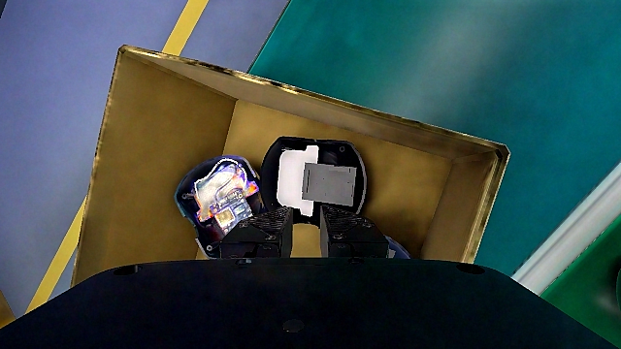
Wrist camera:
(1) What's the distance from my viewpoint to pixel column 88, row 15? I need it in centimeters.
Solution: 151.3 cm.
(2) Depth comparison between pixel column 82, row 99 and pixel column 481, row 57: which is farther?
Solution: Pixel column 82, row 99.
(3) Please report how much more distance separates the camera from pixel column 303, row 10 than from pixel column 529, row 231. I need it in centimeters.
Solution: 6.1 cm.
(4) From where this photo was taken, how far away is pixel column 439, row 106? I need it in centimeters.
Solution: 30.2 cm.
